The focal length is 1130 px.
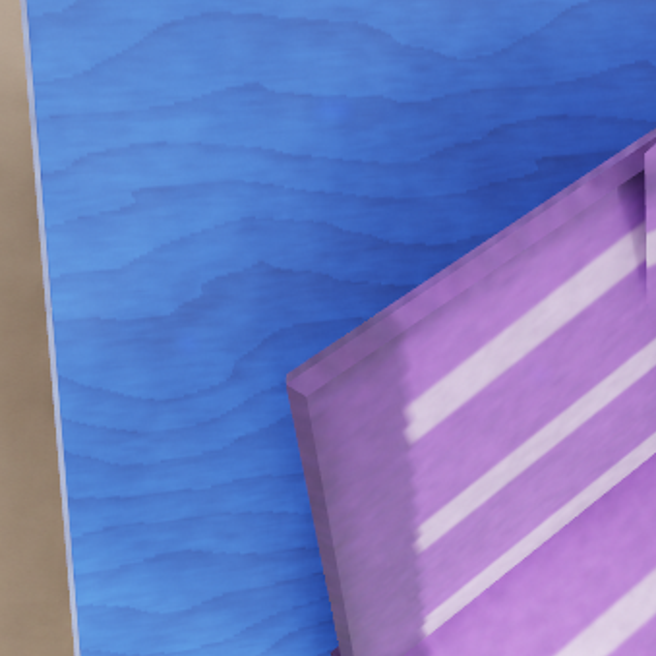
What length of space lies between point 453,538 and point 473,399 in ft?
0.10

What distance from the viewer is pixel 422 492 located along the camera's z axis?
0.15 meters

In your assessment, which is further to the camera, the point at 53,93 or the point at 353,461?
the point at 53,93

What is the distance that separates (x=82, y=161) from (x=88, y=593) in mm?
64

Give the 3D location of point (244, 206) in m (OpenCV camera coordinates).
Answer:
(-0.012, -0.018, 0.169)

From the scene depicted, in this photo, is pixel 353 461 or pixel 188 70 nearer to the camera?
pixel 353 461

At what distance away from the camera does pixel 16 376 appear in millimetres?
262

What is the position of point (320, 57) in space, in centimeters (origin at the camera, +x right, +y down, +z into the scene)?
(-0.1, -4.0, 17.0)

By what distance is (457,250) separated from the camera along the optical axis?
17.9 centimetres

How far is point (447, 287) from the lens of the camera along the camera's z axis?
0.419 feet

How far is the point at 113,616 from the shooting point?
0.17 meters

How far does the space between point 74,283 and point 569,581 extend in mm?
93

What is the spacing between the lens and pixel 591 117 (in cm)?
18.3

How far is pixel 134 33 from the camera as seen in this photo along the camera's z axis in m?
0.16

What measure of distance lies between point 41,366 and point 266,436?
0.350ft

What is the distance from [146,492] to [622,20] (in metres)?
0.10

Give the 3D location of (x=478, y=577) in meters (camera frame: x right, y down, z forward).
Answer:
(0.024, 0.039, 0.177)

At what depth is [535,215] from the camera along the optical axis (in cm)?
13.2

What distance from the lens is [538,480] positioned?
16.8cm
